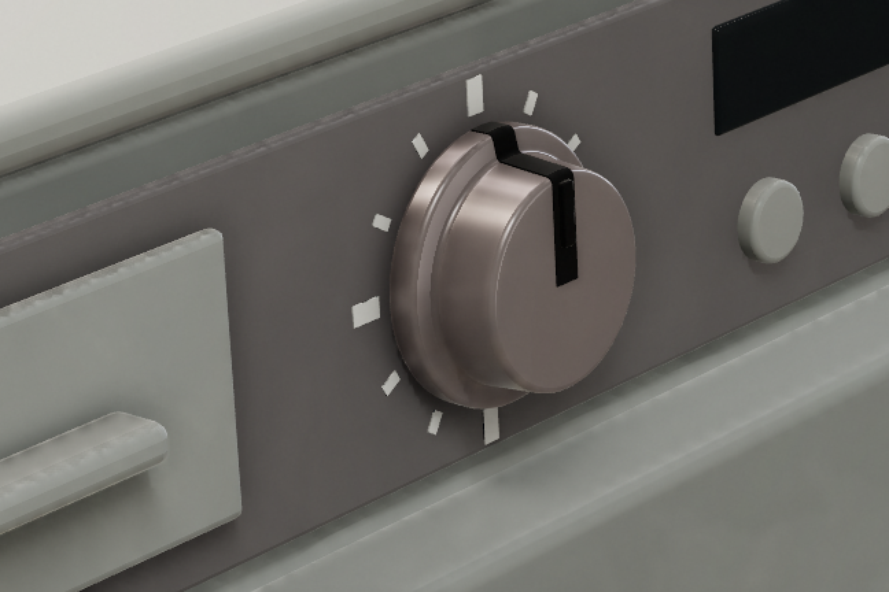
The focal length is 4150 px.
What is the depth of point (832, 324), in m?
0.790
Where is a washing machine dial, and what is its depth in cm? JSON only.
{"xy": [539, 259], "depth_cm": 69.2}
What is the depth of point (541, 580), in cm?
71.5
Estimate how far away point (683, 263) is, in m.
0.753
